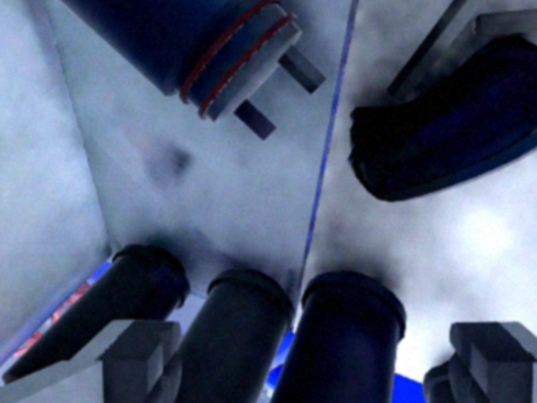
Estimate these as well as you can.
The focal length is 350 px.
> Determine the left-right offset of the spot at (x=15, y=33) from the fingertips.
Left: 10.3 centimetres
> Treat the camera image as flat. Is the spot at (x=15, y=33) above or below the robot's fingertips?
Above
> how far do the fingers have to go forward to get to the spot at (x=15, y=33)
4.2 centimetres
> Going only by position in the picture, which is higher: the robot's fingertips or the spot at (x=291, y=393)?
The robot's fingertips
